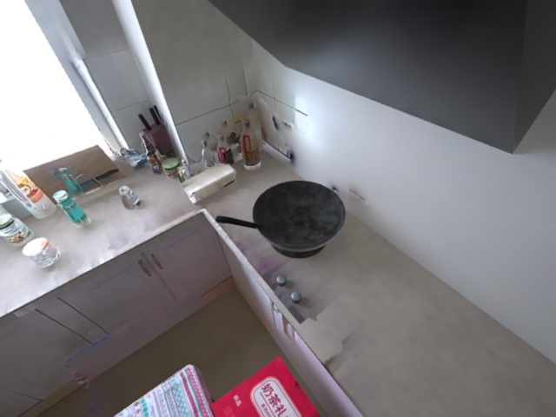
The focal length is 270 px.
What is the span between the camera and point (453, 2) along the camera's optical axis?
308mm

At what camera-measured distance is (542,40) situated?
0.343 m

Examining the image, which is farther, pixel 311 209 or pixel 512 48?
pixel 311 209

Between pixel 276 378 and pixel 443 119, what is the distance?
1.085m

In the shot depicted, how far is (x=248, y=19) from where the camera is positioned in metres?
0.821

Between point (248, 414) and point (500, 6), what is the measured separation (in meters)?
1.276

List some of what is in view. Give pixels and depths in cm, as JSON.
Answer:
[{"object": "wok", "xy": [296, 223], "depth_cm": 119.1}]

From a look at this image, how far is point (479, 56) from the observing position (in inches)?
14.75

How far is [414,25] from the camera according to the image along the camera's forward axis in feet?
1.281

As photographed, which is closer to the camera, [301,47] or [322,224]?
[301,47]

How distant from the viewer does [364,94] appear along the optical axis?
35.23 inches

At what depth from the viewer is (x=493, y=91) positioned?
441mm

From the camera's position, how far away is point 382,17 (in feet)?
1.368

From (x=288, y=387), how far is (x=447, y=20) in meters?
1.203

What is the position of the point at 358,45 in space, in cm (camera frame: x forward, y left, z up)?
(56.2, -16.7, 33.8)

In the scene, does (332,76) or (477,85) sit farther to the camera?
(332,76)

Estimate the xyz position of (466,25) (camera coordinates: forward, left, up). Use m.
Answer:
(0.332, -0.232, 0.224)

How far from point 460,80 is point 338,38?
0.264m
